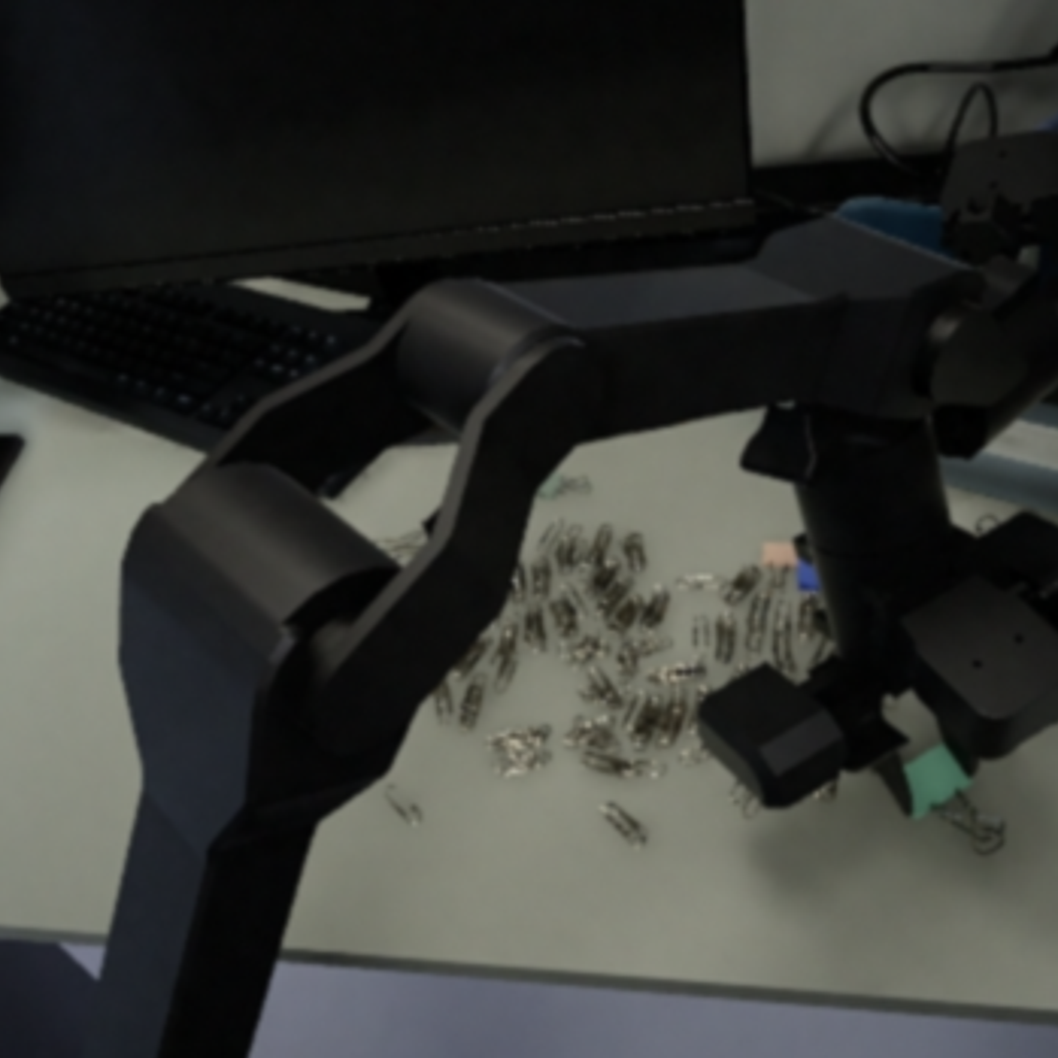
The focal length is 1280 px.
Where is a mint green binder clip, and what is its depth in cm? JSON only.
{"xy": [923, 771], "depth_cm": 59.8}
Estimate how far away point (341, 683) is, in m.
0.297
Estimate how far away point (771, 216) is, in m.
0.902
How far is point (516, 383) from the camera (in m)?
0.315
